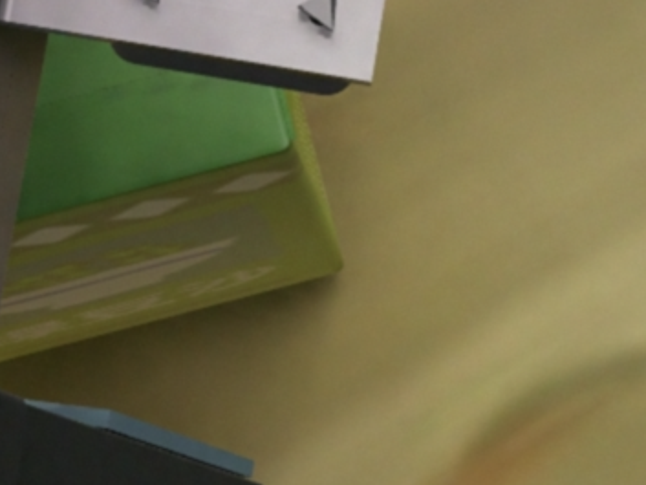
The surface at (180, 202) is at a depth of 384 mm.
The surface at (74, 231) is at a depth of 385 mm.
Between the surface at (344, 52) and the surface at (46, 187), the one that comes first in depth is the surface at (344, 52).
